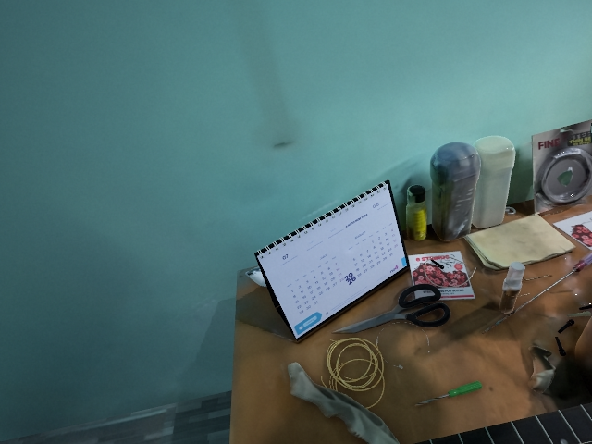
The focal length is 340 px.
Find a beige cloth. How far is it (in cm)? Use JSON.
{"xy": [533, 242], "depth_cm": 60.3}
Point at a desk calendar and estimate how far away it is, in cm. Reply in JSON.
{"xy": [316, 287], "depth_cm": 55.6}
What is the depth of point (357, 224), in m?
0.553
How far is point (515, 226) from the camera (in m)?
0.640
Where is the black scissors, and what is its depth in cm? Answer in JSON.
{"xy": [400, 314], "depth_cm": 56.1}
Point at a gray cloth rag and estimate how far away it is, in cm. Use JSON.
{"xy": [347, 406], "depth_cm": 46.6}
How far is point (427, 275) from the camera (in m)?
0.611
